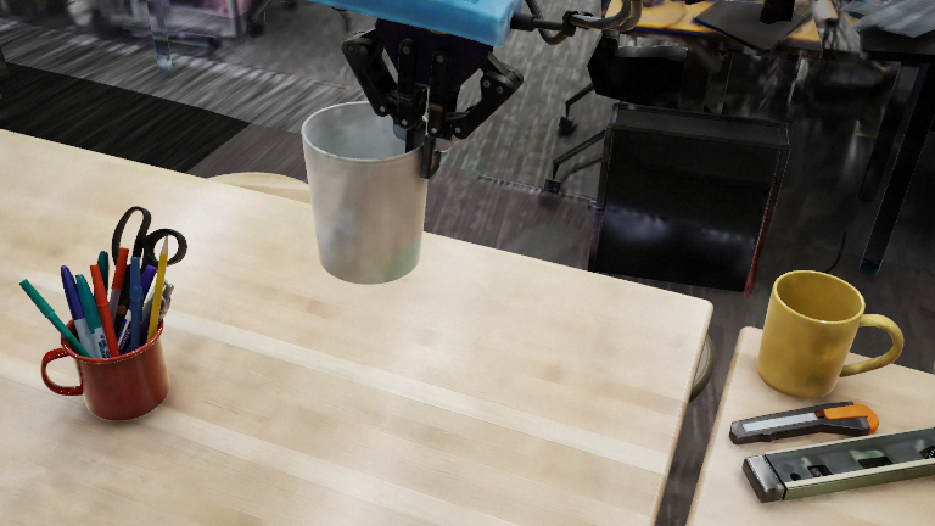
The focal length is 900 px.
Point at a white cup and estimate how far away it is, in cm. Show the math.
Location: (340, 152)
Edges: (357, 102), (382, 283)
Span in the image = √((382 - 357)² + (283 - 102)²) = 183 px
Real span ≈ 14.6 cm
Depth = focal length · real span / span in the image = 900 · 14.6 / 183 = 71.8 cm
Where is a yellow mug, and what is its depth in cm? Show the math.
Location: (801, 328)
Edges: (821, 396), (844, 281)
Span in the image = √((844 - 821)² + (396 - 281)²) = 117 px
Real span ≈ 11.8 cm
Depth = focal length · real span / span in the image = 900 · 11.8 / 117 = 90.8 cm
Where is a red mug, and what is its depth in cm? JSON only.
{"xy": [126, 389], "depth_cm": 83.1}
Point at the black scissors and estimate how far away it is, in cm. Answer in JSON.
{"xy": [141, 238], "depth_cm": 86.4}
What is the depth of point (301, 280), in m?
1.05
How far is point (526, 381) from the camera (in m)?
0.92
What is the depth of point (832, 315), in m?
0.92
